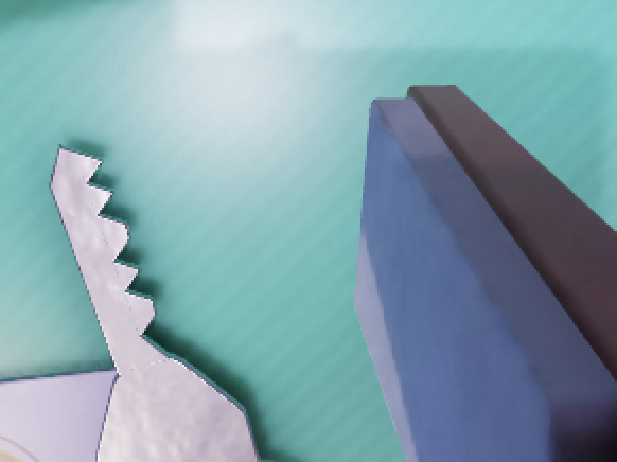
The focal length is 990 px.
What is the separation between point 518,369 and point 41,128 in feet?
0.357

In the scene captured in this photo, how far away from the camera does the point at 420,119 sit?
0.071 metres

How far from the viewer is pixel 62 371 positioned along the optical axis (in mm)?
146

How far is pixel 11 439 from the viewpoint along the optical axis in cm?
14.6

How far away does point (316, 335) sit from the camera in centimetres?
15.2

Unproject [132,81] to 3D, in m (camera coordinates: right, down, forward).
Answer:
(-0.025, -0.021, 0.140)

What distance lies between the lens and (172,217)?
14.5cm

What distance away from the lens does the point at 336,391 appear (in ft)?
0.505

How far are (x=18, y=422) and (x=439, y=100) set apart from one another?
97 mm

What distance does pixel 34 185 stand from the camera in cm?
14.1

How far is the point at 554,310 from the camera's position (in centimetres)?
4.7

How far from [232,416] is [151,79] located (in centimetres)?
5.1

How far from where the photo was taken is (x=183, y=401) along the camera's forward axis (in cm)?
14.6

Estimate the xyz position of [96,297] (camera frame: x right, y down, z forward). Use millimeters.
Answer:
(-31, 10, 142)

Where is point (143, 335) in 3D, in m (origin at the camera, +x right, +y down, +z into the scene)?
(-0.024, 0.015, 0.144)

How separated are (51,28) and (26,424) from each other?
5.9cm

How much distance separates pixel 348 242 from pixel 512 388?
0.105 m
